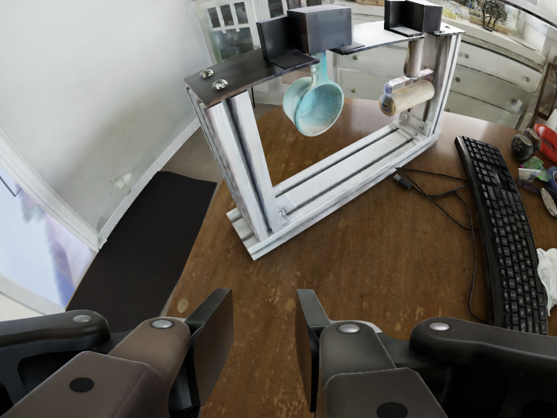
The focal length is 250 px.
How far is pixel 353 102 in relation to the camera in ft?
1.967

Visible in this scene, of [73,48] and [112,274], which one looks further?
[112,274]

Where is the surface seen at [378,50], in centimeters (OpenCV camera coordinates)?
(64.1, -101.8, 131.9)

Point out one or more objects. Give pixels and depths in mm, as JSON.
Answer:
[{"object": "roller", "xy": [419, 91], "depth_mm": 326}, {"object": "black keyboard", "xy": [515, 265], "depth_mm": 275}, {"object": "black cable", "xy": [476, 318], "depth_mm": 268}, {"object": "frame stand", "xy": [245, 180], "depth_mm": 262}, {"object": "chair", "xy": [537, 113], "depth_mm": 906}]

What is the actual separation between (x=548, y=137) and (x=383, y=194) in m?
0.644

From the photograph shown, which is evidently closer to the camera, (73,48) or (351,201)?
(351,201)

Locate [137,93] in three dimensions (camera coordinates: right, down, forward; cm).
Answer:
(-95.2, -77.9, 141.1)

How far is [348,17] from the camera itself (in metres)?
0.183

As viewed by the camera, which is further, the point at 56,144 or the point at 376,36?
the point at 56,144

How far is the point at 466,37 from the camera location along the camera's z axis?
964 millimetres

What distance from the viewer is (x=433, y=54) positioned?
12.34 inches

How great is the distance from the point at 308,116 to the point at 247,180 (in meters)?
0.126

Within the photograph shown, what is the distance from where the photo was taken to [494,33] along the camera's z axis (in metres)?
0.840

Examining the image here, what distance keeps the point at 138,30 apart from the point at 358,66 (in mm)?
1502

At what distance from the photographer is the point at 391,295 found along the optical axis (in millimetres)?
323

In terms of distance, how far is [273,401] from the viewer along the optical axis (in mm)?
264

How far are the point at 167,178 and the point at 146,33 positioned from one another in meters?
1.069

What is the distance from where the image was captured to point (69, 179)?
1134 mm
